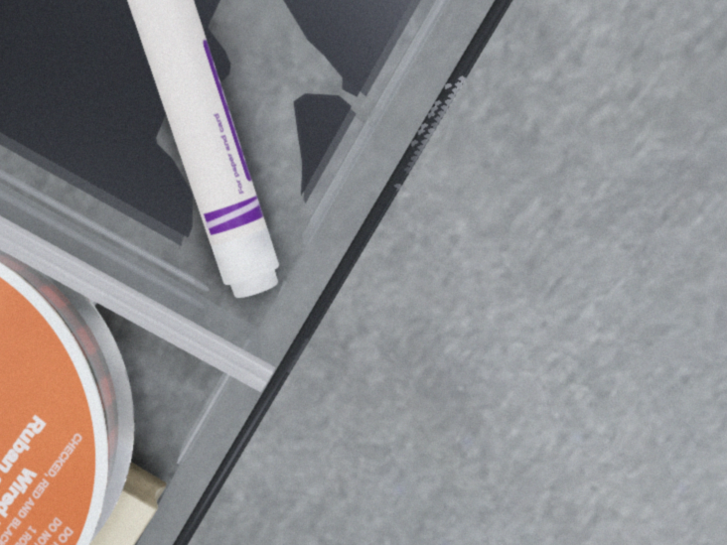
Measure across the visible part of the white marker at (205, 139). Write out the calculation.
Physical size ≈ 1.5 cm
Endpoints: (177, 149), (235, 130)
Size in the image = sqrt((235 - 177)^2 + (149 - 130)^2) = 61 px
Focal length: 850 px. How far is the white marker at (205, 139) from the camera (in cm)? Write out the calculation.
Depth = focal length * physical size / size in the image = 850 * 1.5 / 61 = 20.9 cm
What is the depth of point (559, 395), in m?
0.236
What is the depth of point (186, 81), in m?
0.201
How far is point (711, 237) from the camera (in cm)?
22.3
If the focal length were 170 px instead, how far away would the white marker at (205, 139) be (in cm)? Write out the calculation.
Depth = focal length * physical size / size in the image = 170 * 1.5 / 61 = 4.2 cm
